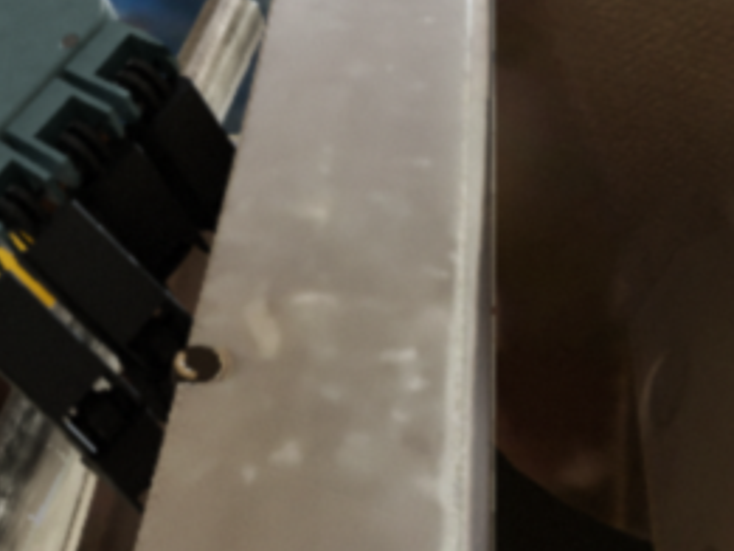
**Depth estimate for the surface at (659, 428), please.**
approximately 23.8 inches

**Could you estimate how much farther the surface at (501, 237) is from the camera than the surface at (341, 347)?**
approximately 12.5 inches

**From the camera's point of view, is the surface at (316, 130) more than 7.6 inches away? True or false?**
true

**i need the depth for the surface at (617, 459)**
approximately 28.9 inches

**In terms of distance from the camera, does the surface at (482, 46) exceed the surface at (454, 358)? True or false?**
true

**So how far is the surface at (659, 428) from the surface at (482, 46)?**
approximately 9.7 inches

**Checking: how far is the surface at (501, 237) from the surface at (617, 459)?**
approximately 6.6 inches

